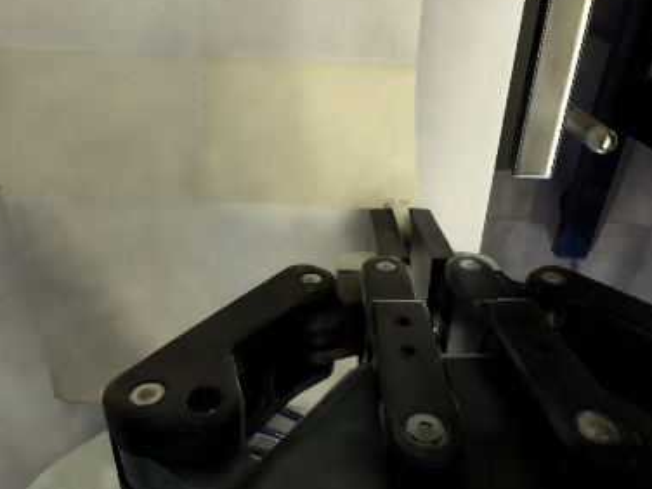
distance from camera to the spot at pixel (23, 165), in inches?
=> That's 6.9 in.
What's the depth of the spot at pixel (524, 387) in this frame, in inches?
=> Maybe 3.4 in.
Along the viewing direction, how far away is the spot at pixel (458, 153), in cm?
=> Roughly 22.0 cm from the viewpoint.
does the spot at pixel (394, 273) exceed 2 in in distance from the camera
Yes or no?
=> Yes
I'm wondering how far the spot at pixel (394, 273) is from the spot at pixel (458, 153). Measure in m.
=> Estimated: 0.113 m.
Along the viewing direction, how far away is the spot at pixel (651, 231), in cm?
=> It's about 115.3 cm away.
